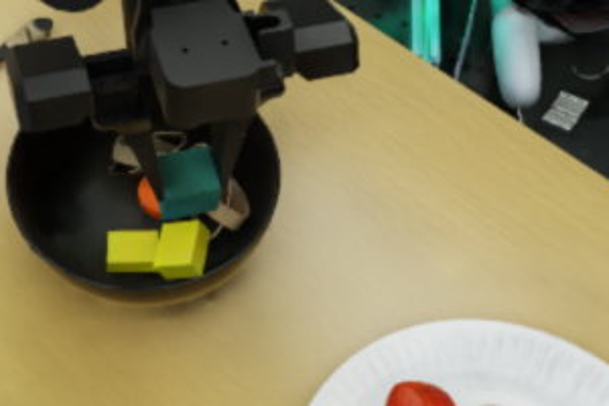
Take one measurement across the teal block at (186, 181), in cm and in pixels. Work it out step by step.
Real size ≈ 3.8 cm
Endpoints: (180, 150), (193, 214)
Size in the image = √((193 − 180)² + (214 − 150)²) = 65 px
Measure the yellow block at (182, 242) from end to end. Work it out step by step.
Real size ≈ 3.7 cm
Endpoints: (176, 277), (187, 221)
Size in the image = √((187 − 176)² + (277 − 221)²) = 57 px
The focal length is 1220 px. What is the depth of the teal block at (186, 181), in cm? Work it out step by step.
Depth = focal length × real size ÷ size in the image = 1220 × 3.8 ÷ 65 = 71.3 cm
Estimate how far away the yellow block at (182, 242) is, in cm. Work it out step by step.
Depth = focal length × real size ÷ size in the image = 1220 × 3.7 ÷ 57 = 79.2 cm
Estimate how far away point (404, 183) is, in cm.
82.7
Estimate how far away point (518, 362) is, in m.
0.725
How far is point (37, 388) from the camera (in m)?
0.746
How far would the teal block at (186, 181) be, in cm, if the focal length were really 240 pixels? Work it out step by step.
Depth = focal length × real size ÷ size in the image = 240 × 3.8 ÷ 65 = 14.0 cm
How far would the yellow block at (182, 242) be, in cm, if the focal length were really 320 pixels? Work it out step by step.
Depth = focal length × real size ÷ size in the image = 320 × 3.7 ÷ 57 = 20.8 cm
